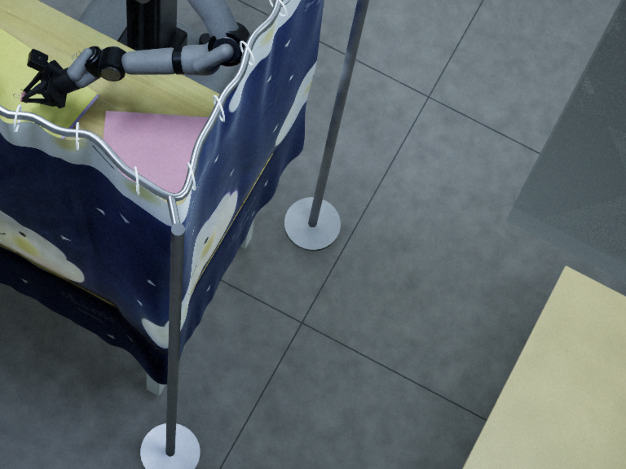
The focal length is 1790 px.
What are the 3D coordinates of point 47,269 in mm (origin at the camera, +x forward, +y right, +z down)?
(4195, -622, 81)

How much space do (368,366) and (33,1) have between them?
4.488 feet

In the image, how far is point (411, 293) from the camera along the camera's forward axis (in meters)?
5.037

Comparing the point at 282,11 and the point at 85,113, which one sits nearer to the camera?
the point at 282,11

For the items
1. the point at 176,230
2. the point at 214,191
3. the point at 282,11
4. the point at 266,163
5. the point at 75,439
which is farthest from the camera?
the point at 75,439

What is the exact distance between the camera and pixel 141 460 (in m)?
4.800

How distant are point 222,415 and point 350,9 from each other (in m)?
1.309

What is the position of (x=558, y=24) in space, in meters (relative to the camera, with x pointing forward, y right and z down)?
(5.384, 0.739, -0.634)

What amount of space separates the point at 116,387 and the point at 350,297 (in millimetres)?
701

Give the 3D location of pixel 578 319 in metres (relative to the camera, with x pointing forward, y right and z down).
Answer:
(4.260, 0.631, 0.203)

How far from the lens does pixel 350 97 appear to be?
524.0cm

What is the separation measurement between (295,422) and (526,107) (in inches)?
46.56

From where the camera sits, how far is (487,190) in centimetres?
516.9

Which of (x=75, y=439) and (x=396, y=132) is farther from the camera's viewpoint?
(x=396, y=132)

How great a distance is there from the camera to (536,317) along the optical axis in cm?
504.2

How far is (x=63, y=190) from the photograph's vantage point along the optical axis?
3.627 m

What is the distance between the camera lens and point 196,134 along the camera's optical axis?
4.345 metres

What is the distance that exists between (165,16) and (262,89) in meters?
1.048

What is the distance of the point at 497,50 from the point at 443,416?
114.4cm

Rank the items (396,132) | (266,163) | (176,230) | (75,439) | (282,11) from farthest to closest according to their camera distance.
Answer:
(396,132), (75,439), (266,163), (282,11), (176,230)

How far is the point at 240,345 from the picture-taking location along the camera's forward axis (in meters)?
4.941

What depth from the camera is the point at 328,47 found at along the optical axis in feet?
17.362

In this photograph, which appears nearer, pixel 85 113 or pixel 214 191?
pixel 214 191
